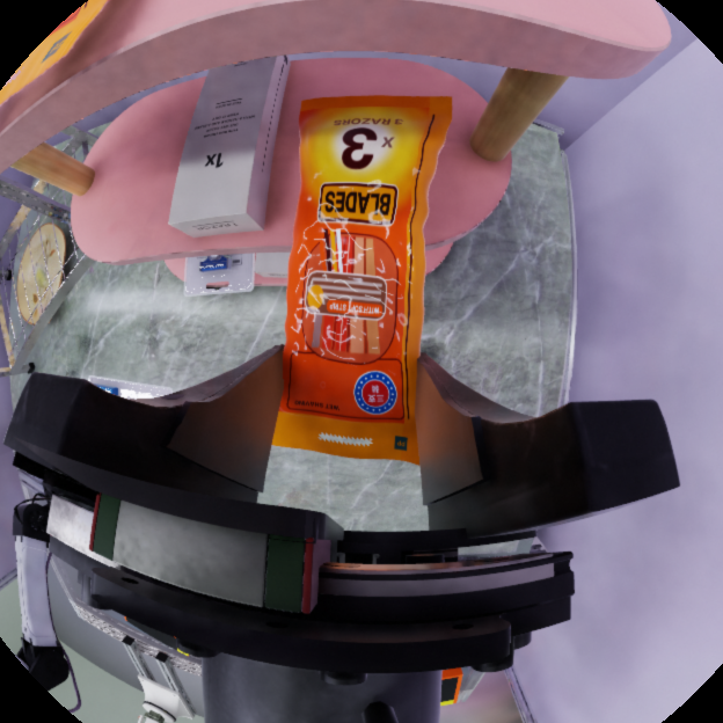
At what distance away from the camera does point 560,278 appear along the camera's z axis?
377 millimetres

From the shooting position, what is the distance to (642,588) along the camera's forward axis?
19.9 cm

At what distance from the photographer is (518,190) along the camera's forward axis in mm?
369

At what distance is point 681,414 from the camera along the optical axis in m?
0.217

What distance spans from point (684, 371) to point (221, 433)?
417mm

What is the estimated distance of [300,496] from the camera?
1.344 ft

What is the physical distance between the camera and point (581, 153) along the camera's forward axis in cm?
37.7

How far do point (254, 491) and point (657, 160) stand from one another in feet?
1.738

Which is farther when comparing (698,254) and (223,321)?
(223,321)

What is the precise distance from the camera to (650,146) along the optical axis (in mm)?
220

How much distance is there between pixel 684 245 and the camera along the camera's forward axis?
0.685 feet

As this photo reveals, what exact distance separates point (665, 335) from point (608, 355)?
4.47 inches

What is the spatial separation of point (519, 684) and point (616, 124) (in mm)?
1006

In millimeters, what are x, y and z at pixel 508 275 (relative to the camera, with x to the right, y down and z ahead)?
(193, -115, 380)

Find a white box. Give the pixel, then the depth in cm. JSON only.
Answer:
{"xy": [240, 107], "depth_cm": 15.3}

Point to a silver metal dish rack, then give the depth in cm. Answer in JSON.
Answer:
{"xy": [75, 275], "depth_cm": 32.8}

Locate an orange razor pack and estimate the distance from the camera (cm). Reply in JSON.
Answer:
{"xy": [363, 185], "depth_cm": 11.9}

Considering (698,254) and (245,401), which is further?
(698,254)

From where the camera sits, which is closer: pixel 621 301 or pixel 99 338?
pixel 621 301

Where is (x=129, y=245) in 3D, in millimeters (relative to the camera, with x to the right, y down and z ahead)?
(-187, -93, 196)
